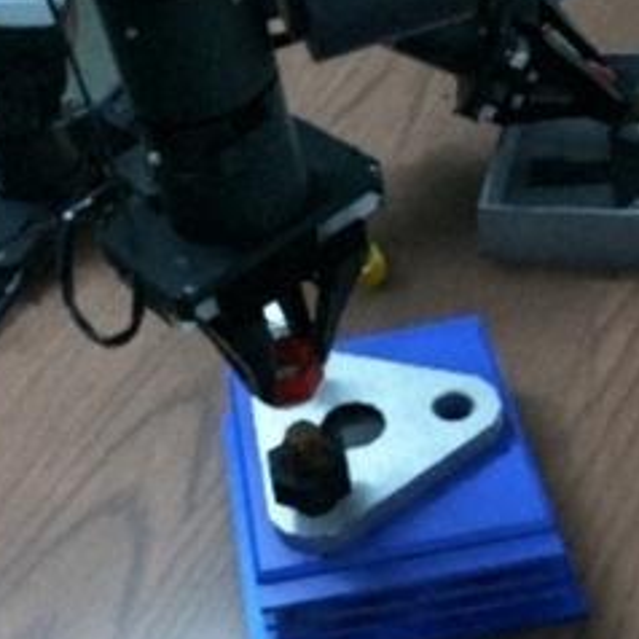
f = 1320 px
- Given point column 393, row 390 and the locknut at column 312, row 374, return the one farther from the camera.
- Point column 393, row 390
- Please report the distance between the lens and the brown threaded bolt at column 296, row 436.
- Roughly 61.1 centimetres
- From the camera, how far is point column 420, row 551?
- Roughly 63.3 centimetres
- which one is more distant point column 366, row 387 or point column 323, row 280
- Point column 366, row 387
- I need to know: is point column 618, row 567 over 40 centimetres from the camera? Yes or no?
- Yes
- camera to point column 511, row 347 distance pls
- Roughly 81.1 centimetres
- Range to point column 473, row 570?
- Roughly 62.6 centimetres
